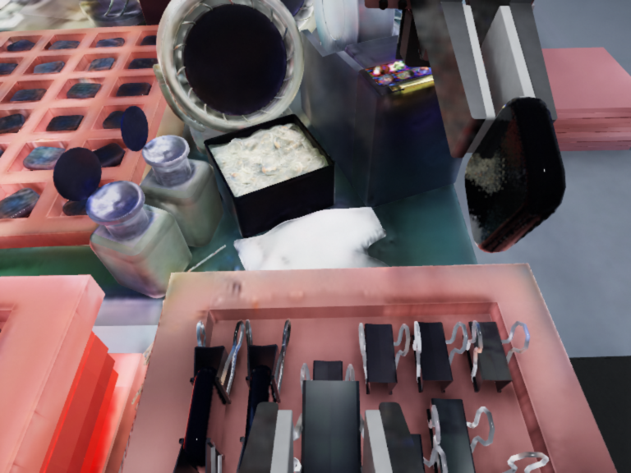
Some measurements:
### Out of the black open box at 278,199 and the spot at pixel 511,210, which one is the farther away?
(1) the black open box at 278,199 (2) the spot at pixel 511,210
1

### Which lies at the greater depth: the clip at 376,356 or the spot at pixel 314,467?
(1) the spot at pixel 314,467 (2) the clip at 376,356
2

### distance the black open box at 278,199 and the clip at 376,356
(1) 30.3 centimeters (2) 20.5 centimeters (3) 13.9 centimeters (4) 9.4 centimeters
2

### How far away does the spot at pixel 83,237 sit from the point where this was shot?
(1) 24.0 centimeters (2) 39.2 centimeters (3) 64.1 centimeters
2

### The spot at pixel 614,452 or the spot at pixel 340,43, which one's closer?
(1) the spot at pixel 614,452 (2) the spot at pixel 340,43
2

